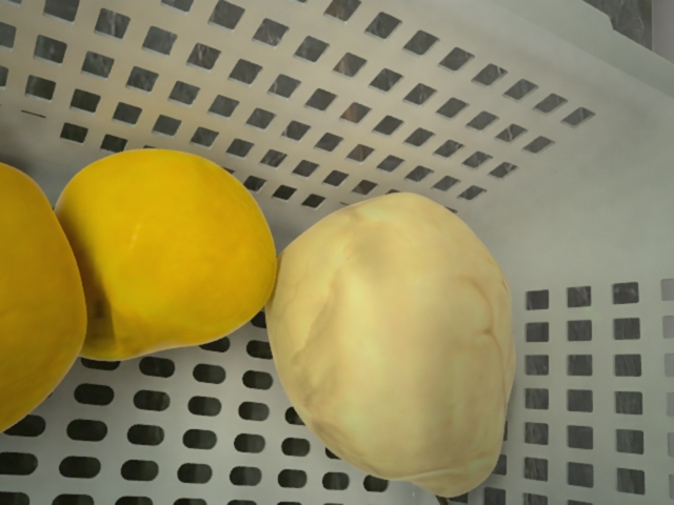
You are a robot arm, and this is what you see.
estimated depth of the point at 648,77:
15.9 centimetres
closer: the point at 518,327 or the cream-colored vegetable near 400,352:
the cream-colored vegetable near 400,352
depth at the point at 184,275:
14.2 centimetres
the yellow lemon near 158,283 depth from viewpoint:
14.2 centimetres
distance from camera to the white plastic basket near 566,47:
14.8 centimetres
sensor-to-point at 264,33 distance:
23.4 centimetres
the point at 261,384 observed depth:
21.0 centimetres
